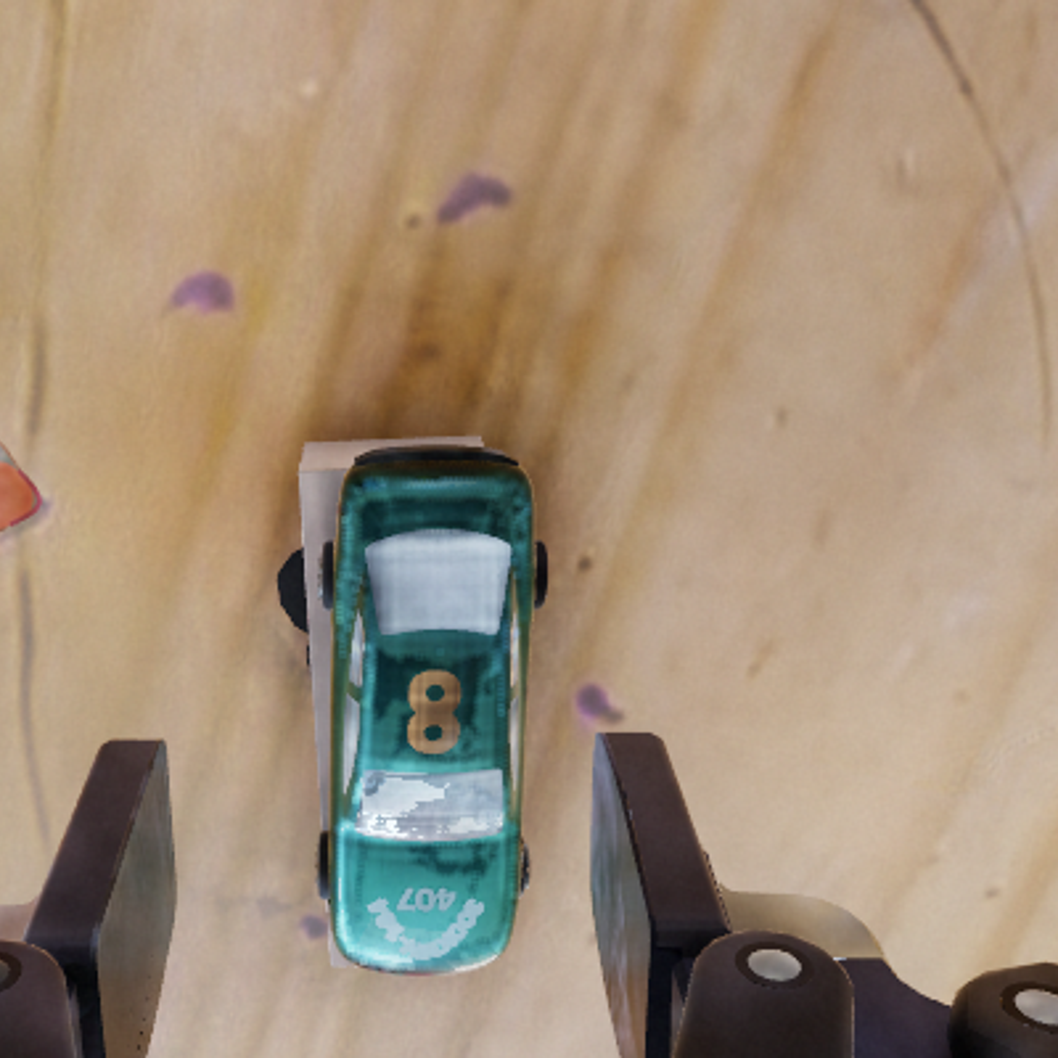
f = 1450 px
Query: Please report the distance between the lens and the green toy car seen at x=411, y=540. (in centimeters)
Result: The estimated depth of the green toy car seen at x=411, y=540 from the camera is 17.7 cm.
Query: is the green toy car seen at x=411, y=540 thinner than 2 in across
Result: yes
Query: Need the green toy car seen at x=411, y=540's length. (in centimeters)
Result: At its longest, the green toy car seen at x=411, y=540 measures roughly 7.2 cm.
